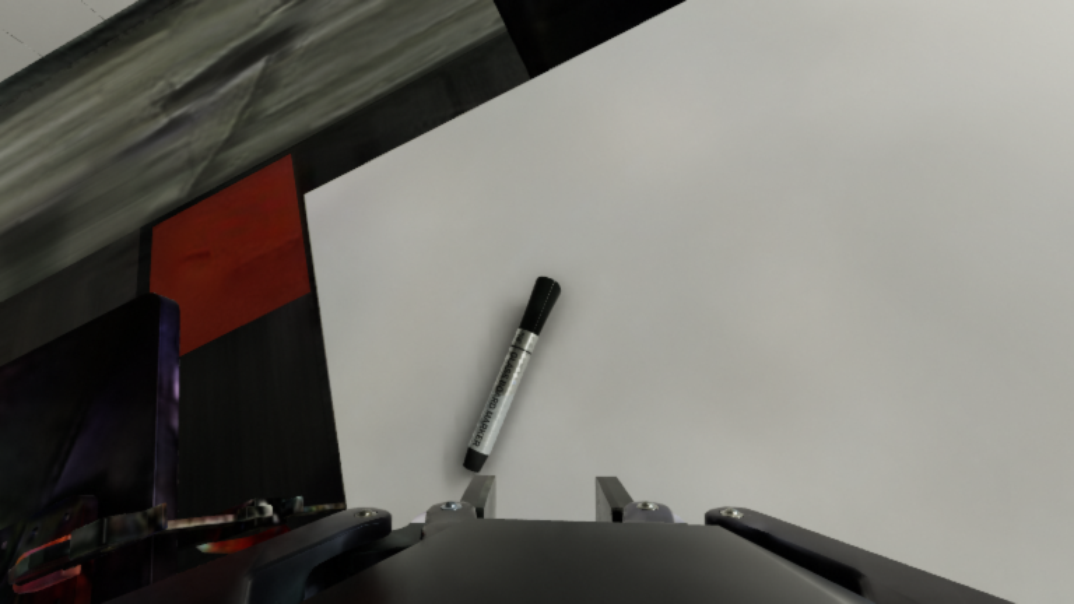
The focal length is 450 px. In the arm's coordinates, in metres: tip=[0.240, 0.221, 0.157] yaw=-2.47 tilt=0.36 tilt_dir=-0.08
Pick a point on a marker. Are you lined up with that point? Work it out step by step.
Marker: at (512, 371)
Spot straight below the gripper: (600, 498)
Offset right in the image ~ -0.052 m
Offset up in the image ~ 0.078 m
Image right, in the arm's axes = (cos(yaw), sin(yaw)) = (cos(-2.47), sin(-2.47)) = (-0.783, -0.622)
Image up, in the arm's axes = (-sin(yaw), cos(yaw)) = (0.622, -0.783)
Move = offset right * image right + offset up * image up = -0.052 * (-0.783, -0.622) + 0.078 * (0.622, -0.783) = (0.089, -0.029) m
New position = tip + move = (0.240, 0.221) + (0.089, -0.029) = (0.329, 0.192) m
Length of the move = sqrt(0.089**2 + (-0.029)**2) = 0.094 m
Lined up (within 0.02 m)? 0.094 >= 0.02, so no
